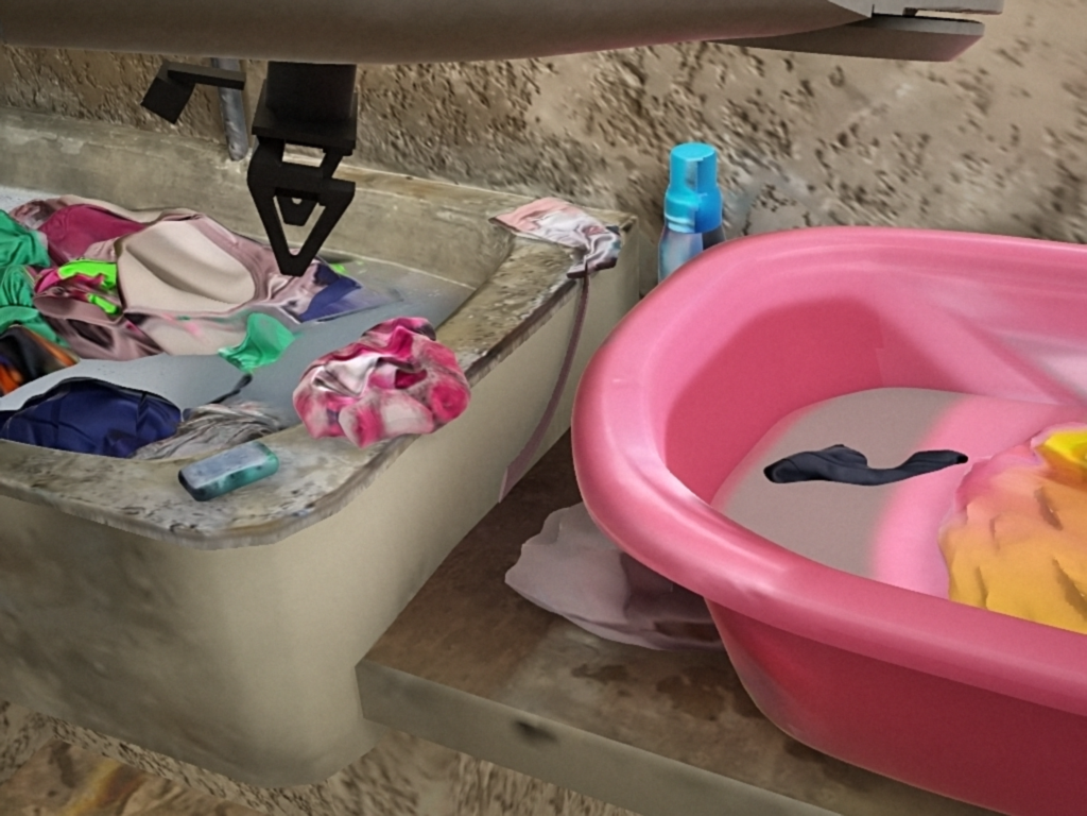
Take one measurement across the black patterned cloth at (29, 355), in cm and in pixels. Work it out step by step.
Physical size ≈ 5.0 cm
Opposite edges: (16, 324), (40, 378)
Size in pixels = √((40 − 16)² + (378 − 324)²) = 59 px
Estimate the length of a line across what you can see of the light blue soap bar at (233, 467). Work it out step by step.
Physical size ≈ 6.2 cm
Opposite edges: (184, 488), (273, 452)
Size in pixels = √((273 − 184)² + (488 − 452)²) = 96 px
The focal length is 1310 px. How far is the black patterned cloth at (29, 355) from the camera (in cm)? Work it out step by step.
Depth = focal length × physical size ÷ size in pixels = 1310 × 5.0 ÷ 59 = 111.0 cm
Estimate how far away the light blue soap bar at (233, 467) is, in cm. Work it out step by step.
Depth = focal length × physical size ÷ size in pixels = 1310 × 6.2 ÷ 96 = 84.6 cm
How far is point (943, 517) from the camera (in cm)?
84.6
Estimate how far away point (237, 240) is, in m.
1.30
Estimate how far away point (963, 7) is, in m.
0.44
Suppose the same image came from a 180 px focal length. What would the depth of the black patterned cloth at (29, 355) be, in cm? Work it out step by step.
Depth = focal length × physical size ÷ size in pixels = 180 × 5.0 ÷ 59 = 15.3 cm
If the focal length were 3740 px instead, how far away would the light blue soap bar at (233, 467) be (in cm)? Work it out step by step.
Depth = focal length × physical size ÷ size in pixels = 3740 × 6.2 ÷ 96 = 241.5 cm
